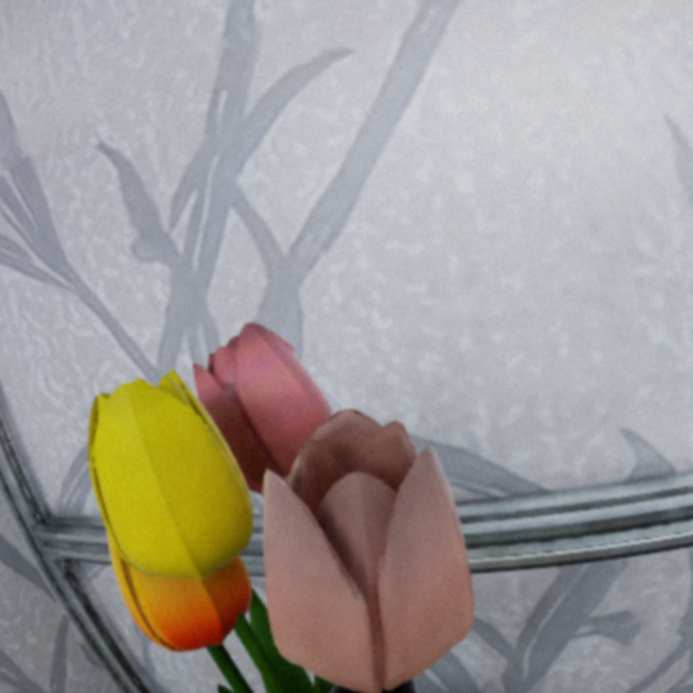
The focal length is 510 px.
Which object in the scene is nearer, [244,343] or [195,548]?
[195,548]

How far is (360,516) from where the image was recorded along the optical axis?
0.058 meters

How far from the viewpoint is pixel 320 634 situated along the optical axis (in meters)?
0.059

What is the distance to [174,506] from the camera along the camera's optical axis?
88 mm

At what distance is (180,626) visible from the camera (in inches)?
3.84

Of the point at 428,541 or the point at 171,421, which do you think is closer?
the point at 428,541

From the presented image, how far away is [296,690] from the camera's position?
0.456 ft

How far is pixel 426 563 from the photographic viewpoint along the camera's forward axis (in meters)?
0.059

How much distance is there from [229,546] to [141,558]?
1.8cm

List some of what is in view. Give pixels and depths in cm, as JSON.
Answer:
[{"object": "flowers", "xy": [411, 592], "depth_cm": 5.8}]

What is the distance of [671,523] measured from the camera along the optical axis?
0.741 feet

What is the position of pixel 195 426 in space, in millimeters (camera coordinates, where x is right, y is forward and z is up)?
(-29, 93, -15)

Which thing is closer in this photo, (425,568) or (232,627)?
(425,568)

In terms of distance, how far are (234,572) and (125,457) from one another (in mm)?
42

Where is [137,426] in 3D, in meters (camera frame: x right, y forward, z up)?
(-0.038, 0.087, -0.014)

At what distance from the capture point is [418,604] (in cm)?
5.9
